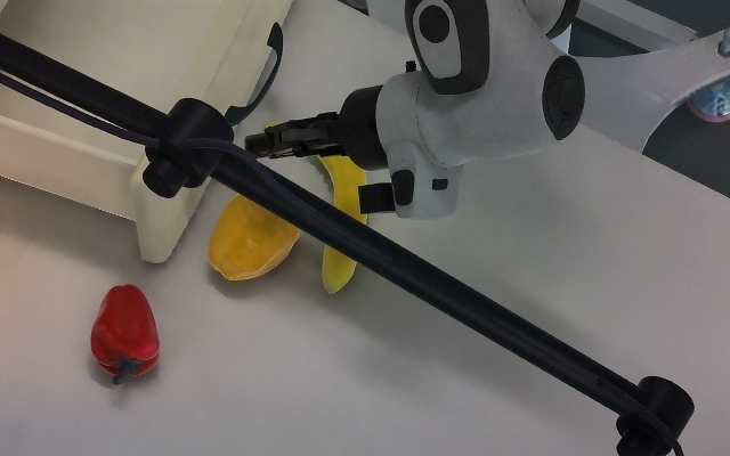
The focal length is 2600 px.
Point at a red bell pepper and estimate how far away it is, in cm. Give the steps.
Position in the image: (134, 325)
Edge pixels: (104, 296), (143, 373)
Apparent size = √((143 − 104)² + (373 − 296)²) = 86 px
Physical size ≈ 8.1 cm
Distance from the camera = focal length × physical size ÷ apparent size = 2600 × 8.1 ÷ 86 = 244.9 cm
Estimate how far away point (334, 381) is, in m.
2.456
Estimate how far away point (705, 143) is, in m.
3.478
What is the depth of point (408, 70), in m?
2.302
